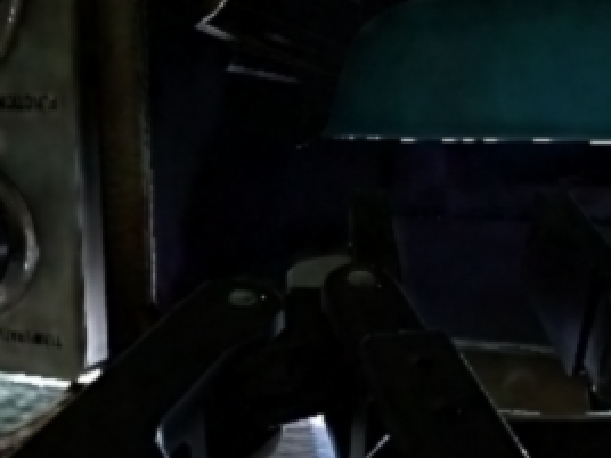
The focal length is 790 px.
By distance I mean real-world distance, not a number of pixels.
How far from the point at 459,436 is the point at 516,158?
383mm

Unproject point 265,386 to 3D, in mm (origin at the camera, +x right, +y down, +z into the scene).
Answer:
(-6, 24, 119)

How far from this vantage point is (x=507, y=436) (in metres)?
0.083

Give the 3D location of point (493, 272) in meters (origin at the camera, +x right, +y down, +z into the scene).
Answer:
(0.065, 0.016, 0.275)

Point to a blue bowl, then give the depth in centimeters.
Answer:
(416, 48), 20.7 centimeters

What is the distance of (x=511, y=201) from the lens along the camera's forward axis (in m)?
0.442

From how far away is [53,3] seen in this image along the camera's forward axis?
0.628ft

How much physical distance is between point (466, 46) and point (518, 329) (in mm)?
70

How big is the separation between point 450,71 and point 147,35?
7.5cm

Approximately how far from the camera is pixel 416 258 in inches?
11.97

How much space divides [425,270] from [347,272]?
0.520 feet

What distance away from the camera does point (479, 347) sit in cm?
18.0

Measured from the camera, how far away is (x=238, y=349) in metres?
0.109

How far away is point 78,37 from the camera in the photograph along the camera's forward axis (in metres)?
0.195

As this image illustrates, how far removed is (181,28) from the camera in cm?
21.8

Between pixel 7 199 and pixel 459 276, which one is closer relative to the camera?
pixel 7 199
